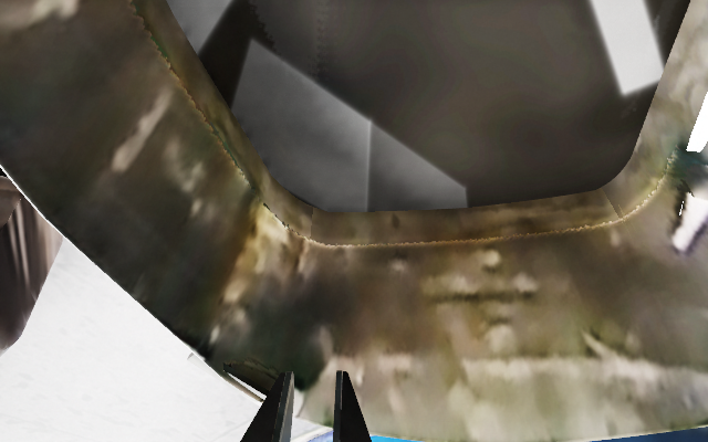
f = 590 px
What is the distance between the camera and pixel 320,172?
Answer:
0.237 meters.
I'm trying to tell which is farther from the camera, pixel 50,423 or pixel 576,174.
Answer:
Pixel 50,423.
Check whether pixel 693,164 lies at a greater depth than pixel 391,221. Return a boolean.
Answer:
False
Estimate the real-world distance between pixel 552,435 and pixel 30,122.
Answer:
0.175 meters.
How far back from the lens is pixel 30,122?
Answer:
0.130 meters.
Under 0.1 meters from the camera, pixel 552,435? Return a boolean.
Answer:
False
